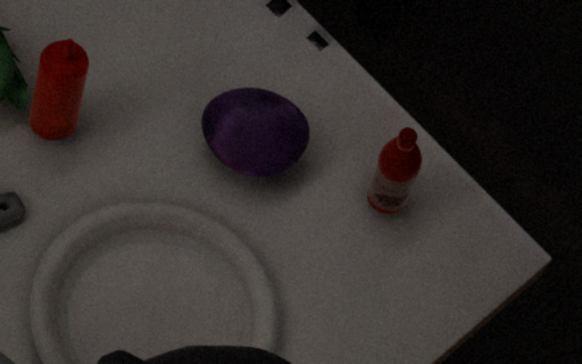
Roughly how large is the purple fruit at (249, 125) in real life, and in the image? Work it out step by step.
Physical span: about 7.6 cm
Edge pixels: (219, 94), (291, 167)
Span in the image = sqrt((291 - 219)^2 + (167 - 94)^2) = 103 px
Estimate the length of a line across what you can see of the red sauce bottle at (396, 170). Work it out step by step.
Physical span: about 3.1 cm
Edge pixels: (376, 162), (416, 178)
Span in the image = sqrt((416 - 376)^2 + (178 - 162)^2) = 43 px
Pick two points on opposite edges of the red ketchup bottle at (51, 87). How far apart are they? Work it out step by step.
Physical span: about 3.5 cm
Edge pixels: (35, 85), (82, 93)
Span in the image = sqrt((82 - 35)^2 + (93 - 85)^2) = 48 px
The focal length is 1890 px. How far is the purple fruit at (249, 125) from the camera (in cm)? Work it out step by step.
Depth = focal length * physical span / span in the image = 1890 * 7.6 / 103 = 139.5 cm
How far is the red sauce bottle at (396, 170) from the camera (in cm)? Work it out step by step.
Depth = focal length * physical span / span in the image = 1890 * 3.1 / 43 = 136.3 cm
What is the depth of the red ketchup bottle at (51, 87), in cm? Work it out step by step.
Depth = focal length * physical span / span in the image = 1890 * 3.5 / 48 = 137.8 cm
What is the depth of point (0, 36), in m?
1.397
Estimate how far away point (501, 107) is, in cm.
242.6
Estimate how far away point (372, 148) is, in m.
1.458
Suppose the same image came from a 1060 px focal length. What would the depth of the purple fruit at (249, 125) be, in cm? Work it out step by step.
Depth = focal length * physical span / span in the image = 1060 * 7.6 / 103 = 78.2 cm
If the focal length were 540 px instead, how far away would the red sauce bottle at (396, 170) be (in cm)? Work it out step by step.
Depth = focal length * physical span / span in the image = 540 * 3.1 / 43 = 38.9 cm
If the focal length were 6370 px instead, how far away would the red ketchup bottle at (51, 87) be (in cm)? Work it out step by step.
Depth = focal length * physical span / span in the image = 6370 * 3.5 / 48 = 464.5 cm
